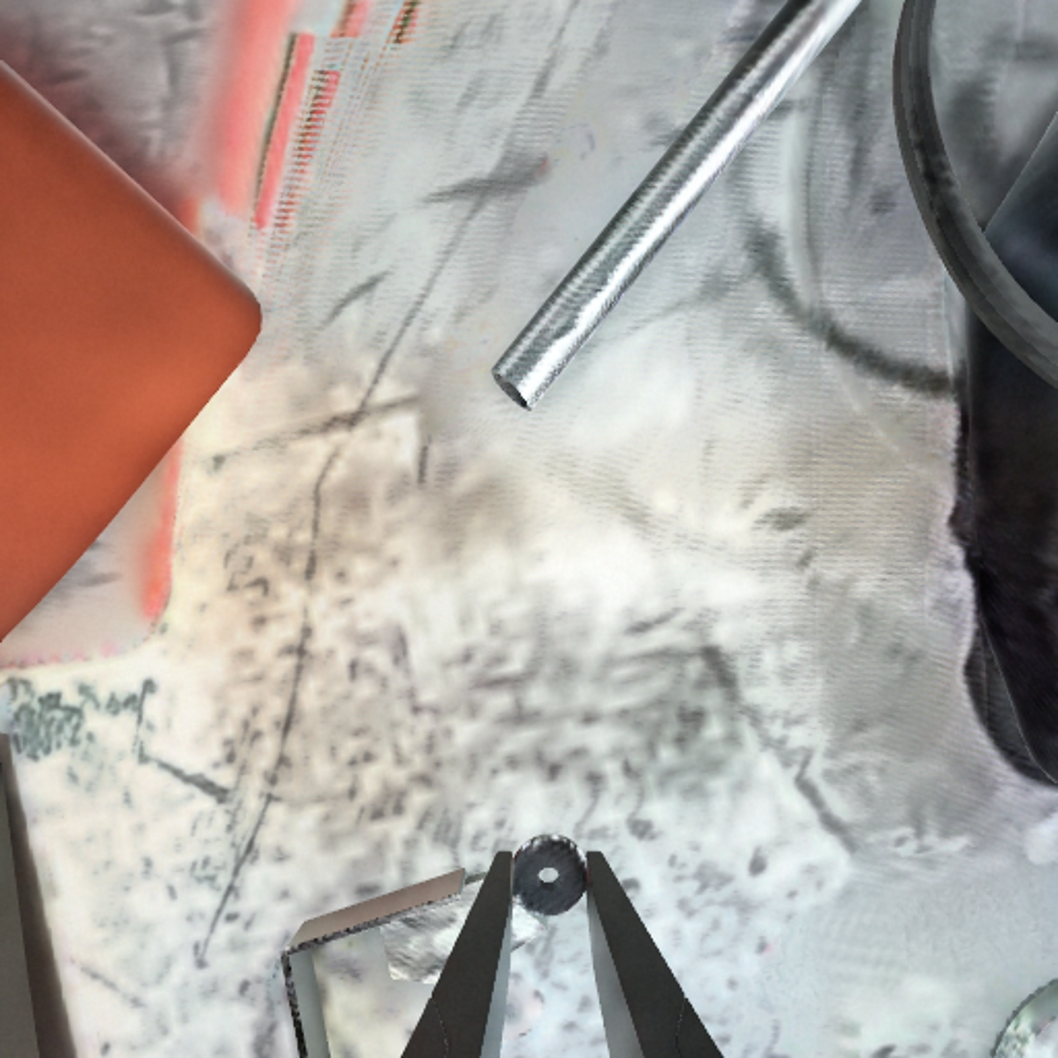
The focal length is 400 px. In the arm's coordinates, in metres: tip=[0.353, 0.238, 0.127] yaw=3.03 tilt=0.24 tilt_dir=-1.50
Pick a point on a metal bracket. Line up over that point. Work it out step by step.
Metal bracket: at (418, 941)
Going straight down, the gripper lands at: (545, 762)
Error right in the image ≈ -0.048 m
Error up in the image ≈ -0.064 m
Image right, in the arm's axes = (cos(yaw), sin(yaw)) = (cos(3.03), sin(3.03)) = (-0.994, 0.111)
Image up, in the arm's axes = (-sin(yaw), cos(yaw)) = (-0.111, -0.994)
Move = error right * image right + error up * image up = -0.048 * (-0.994, 0.111) + (-0.064) * (-0.111, -0.994) = (0.055, 0.058) m
New position = tip + move = (0.353, 0.238) + (0.055, 0.058) = (0.408, 0.296) m
Distance to move = sqrt(0.055^2 + 0.058^2) = 0.080 m
Lined up already (within 0.02 m)? 0.080 >= 0.02, so no
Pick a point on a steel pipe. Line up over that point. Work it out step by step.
Steel pipe: at (544, 350)
Going straight down, the gripper lands at: (545, 762)
Error right in the image ≈ 0.001 m
Error up in the image ≈ 0.155 m
Image right, in the arm's axes = (cos(yaw), sin(yaw)) = (cos(3.03), sin(3.03)) = (-0.994, 0.111)
Image up, in the arm's axes = (-sin(yaw), cos(yaw)) = (-0.111, -0.994)
Move = error right * image right + error up * image up = 0.001 * (-0.994, 0.111) + 0.155 * (-0.111, -0.994) = (-0.018, -0.154) m
New position = tip + move = (0.353, 0.238) + (-0.018, -0.154) = (0.335, 0.084) m
Distance to move = sqrt((-0.018)^2 + (-0.154)^2) = 0.155 m
Lined up already (within 0.02 m)? 0.155 >= 0.02, so no
